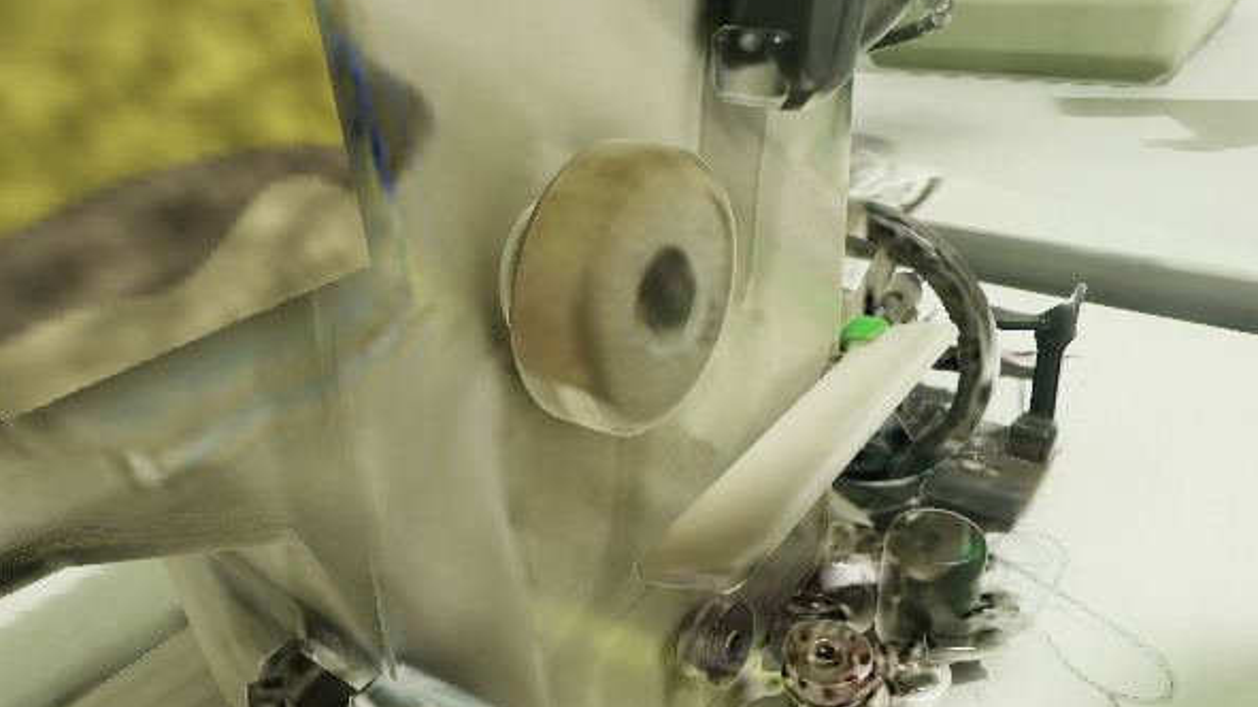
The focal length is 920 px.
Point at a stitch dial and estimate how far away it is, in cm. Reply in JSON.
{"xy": [652, 273], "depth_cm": 12.7}
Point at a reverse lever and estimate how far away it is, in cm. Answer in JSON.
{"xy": [743, 531], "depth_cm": 16.2}
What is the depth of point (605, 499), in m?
0.170
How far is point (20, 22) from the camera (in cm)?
8.0
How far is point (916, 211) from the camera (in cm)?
45.9
